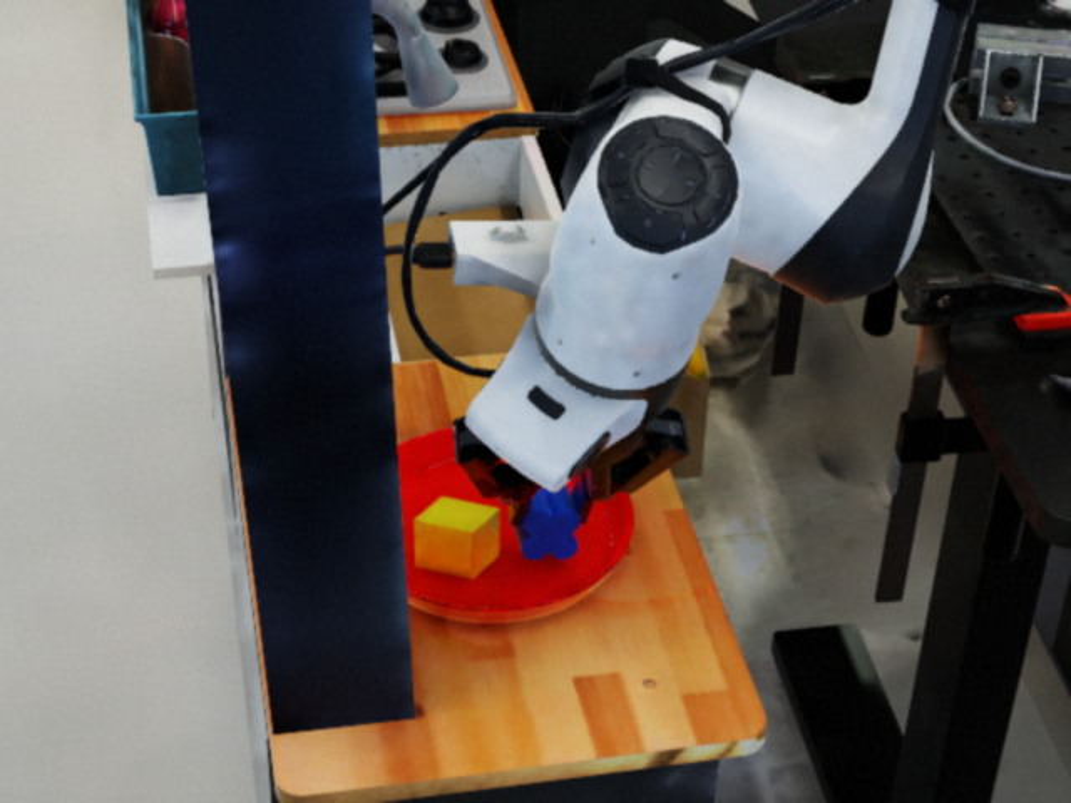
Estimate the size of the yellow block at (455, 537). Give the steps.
Actual span: about 4.7 cm
Edge pixels: (448, 573), (464, 500)
Span in the image = sqrt((464 - 448)^2 + (573 - 500)^2) = 75 px
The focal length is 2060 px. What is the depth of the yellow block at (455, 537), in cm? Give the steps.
Distance = focal length * actual span / span in the image = 2060 * 4.7 / 75 = 129.1 cm
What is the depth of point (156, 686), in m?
2.002
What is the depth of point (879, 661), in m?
2.048
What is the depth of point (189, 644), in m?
2.048
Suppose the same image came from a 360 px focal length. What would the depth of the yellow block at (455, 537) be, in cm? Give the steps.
Distance = focal length * actual span / span in the image = 360 * 4.7 / 75 = 22.6 cm
